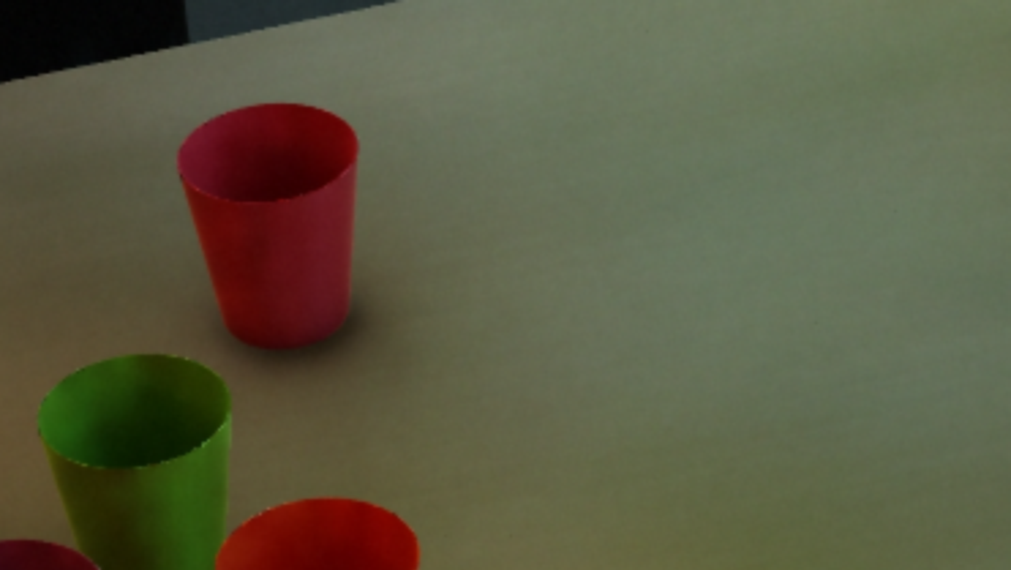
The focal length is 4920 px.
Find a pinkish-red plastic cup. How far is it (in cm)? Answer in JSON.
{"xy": [241, 203], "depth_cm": 201.2}
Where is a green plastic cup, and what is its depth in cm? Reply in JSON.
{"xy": [153, 522], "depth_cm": 189.1}
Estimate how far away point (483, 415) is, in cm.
201.8
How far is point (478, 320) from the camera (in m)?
2.073
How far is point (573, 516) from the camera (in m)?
1.958
